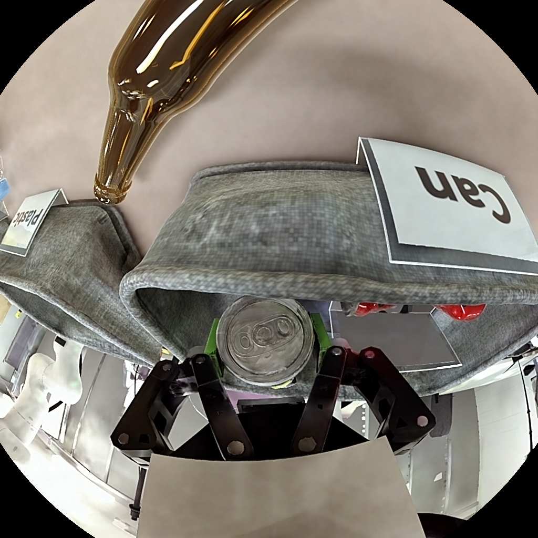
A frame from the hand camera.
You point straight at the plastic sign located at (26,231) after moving 25.3 cm left and 8.7 cm up.
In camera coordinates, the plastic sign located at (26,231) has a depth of 12.6 cm.
